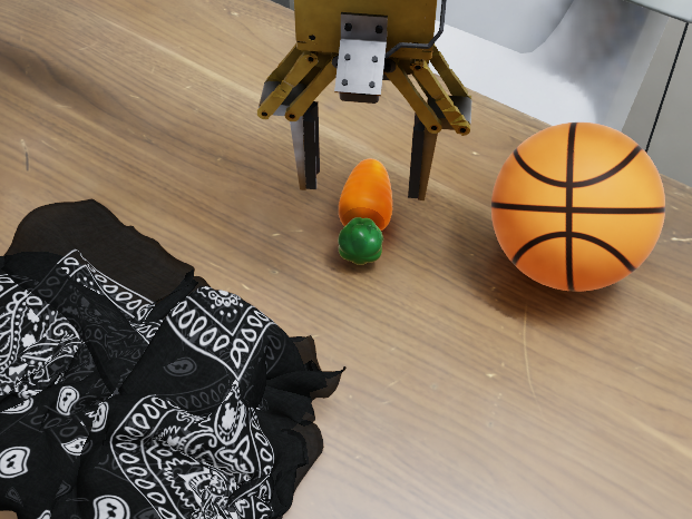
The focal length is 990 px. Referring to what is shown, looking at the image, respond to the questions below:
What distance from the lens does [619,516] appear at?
60.7 cm

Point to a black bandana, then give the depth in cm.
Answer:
(99, 414), 58.5 cm

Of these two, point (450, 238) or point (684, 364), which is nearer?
point (684, 364)

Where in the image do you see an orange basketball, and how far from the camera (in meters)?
(605,183), 0.630 meters

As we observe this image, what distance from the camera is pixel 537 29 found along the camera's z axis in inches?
42.28

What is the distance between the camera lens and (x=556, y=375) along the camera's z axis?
67.0cm

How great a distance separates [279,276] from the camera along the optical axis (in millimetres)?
725

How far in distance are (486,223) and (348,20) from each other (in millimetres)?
237

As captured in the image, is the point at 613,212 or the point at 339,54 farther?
the point at 613,212

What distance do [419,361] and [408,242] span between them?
10.6 centimetres

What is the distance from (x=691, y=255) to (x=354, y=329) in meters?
0.26

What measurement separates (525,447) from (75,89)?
0.49 metres

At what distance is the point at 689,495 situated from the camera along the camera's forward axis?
616 millimetres

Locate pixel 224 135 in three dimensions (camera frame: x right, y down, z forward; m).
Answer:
(-0.100, -0.103, 0.818)

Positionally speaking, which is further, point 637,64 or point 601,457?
point 637,64

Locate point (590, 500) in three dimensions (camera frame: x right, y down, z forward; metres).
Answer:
(0.151, 0.149, 0.614)

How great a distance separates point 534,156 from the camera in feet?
2.14

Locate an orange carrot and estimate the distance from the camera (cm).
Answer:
(368,212), 71.9 cm

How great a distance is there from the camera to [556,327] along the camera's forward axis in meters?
0.69

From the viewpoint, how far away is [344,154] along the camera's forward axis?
2.634 feet
